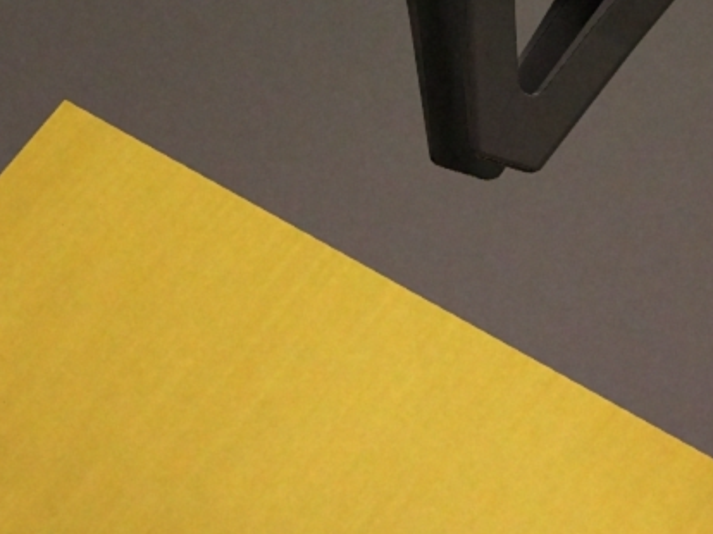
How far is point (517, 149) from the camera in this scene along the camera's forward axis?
1442 mm

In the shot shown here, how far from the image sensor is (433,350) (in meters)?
2.056

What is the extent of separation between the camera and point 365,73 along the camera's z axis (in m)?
3.016

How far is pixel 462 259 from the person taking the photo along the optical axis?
9.712ft

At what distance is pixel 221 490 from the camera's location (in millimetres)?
2029

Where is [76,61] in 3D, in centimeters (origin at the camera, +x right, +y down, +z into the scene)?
(-11.9, -8.7, 302.1)

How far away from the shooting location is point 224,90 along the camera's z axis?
301.1 cm

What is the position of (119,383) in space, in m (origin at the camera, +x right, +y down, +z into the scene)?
(-0.068, 0.033, 2.051)

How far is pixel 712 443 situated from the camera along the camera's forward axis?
290.6cm

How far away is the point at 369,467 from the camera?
6.671 feet

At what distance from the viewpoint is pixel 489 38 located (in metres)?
1.438
